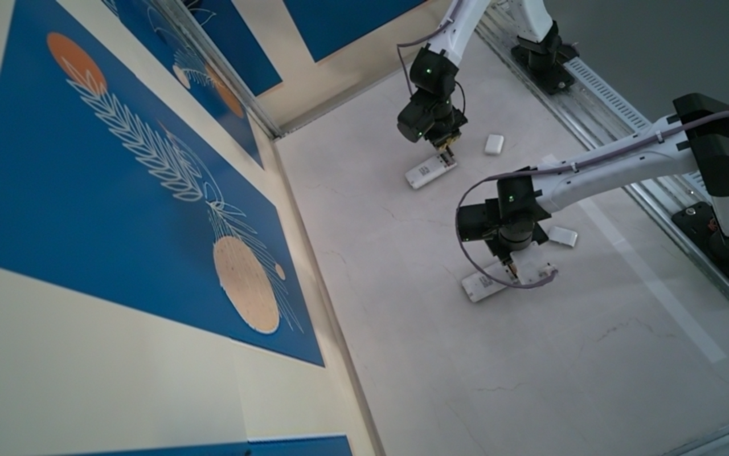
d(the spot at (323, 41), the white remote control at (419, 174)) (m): 0.49
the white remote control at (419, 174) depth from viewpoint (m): 1.03
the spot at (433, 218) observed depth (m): 0.99
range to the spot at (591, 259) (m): 0.83
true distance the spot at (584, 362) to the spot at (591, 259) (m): 0.21
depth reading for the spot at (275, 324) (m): 0.66
